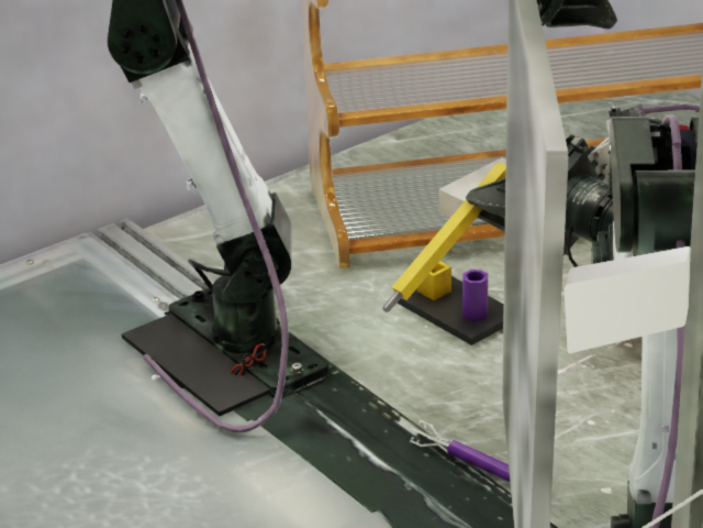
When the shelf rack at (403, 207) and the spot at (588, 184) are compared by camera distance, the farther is the shelf rack at (403, 207).
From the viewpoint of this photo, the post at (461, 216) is 6.6 ft away.
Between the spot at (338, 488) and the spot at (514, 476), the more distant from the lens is the spot at (338, 488).
